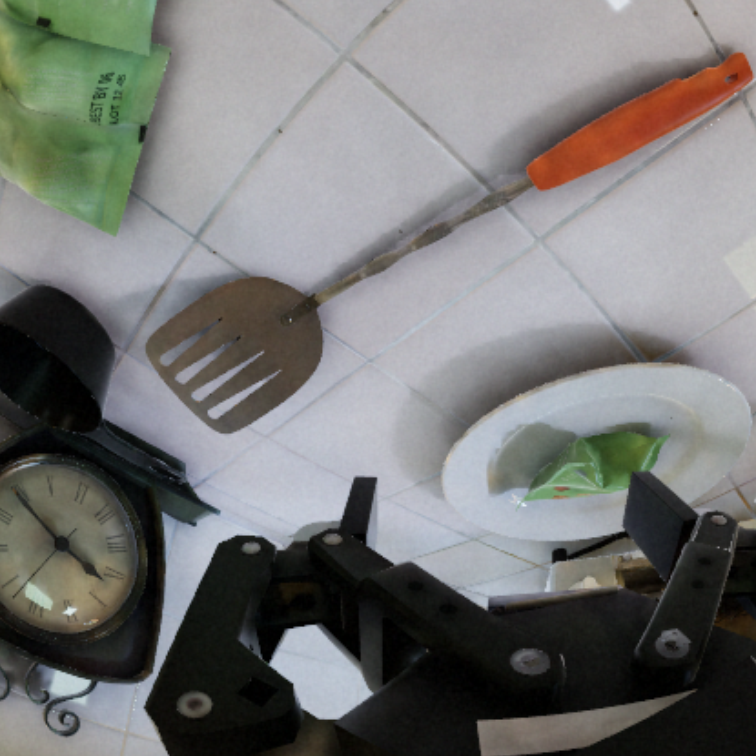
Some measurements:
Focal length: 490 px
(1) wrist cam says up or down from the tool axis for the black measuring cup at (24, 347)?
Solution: up
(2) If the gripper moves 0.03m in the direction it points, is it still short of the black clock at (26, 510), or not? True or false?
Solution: true
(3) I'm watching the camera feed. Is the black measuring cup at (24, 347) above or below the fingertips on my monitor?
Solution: above
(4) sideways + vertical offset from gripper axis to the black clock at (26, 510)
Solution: 0.289m left and 0.074m down
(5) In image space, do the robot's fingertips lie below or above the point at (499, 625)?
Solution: above
